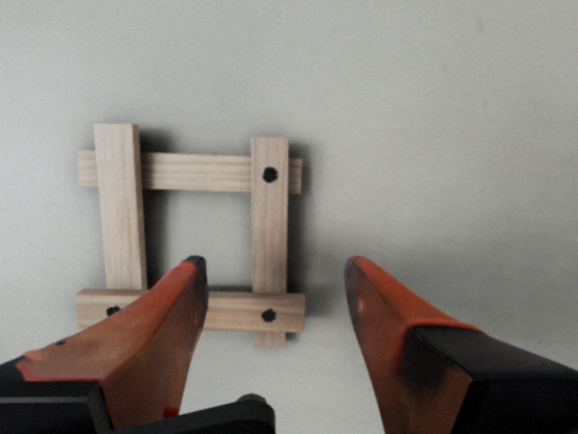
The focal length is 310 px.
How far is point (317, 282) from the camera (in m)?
0.17
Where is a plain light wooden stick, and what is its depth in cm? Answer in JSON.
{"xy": [161, 177], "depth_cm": 15.0}
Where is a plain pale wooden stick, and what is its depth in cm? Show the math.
Pixel: (124, 263)
Edges: (115, 123), (125, 289)
Size in pixels = √((125 - 115)² + (289 - 123)²) = 166 px
Physical size ≈ 8.0 cm
Distance from the camera = focal length · physical size / size in pixels = 310 · 8.0 / 166 = 14.9 cm
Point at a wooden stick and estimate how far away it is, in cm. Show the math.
Pixel: (268, 231)
Edges: (269, 136), (269, 292)
Size in pixels = 292 - 136 = 156 px
Physical size ≈ 7.7 cm
Distance from the camera = focal length · physical size / size in pixels = 310 · 7.7 / 156 = 15.3 cm
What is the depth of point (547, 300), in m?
0.17
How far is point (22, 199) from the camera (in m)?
0.15
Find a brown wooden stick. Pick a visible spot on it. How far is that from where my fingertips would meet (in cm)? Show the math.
Where the fingertips would meet: at (281, 276), depth ≈ 12.1 cm
Brown wooden stick: at (227, 311), depth ≈ 14.9 cm
Forward = object depth - fingertip depth = 14.9 - 12.1 = 2.8 cm
Right of the fingertips ≈ -2.7 cm
Down from the fingertips ≈ 2.4 cm
Distance = √(forward² + right² + down²) = √(2.8² + (-2.7)² + 2.4²) = 4.6 cm
